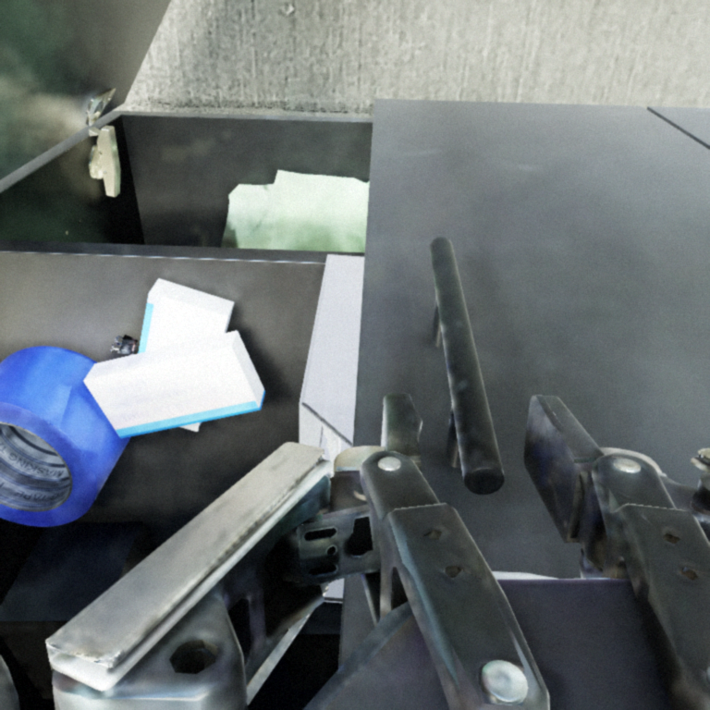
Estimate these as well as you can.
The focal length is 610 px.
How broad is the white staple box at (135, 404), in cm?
5.8 centimeters.

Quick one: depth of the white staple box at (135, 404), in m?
0.427 meters.

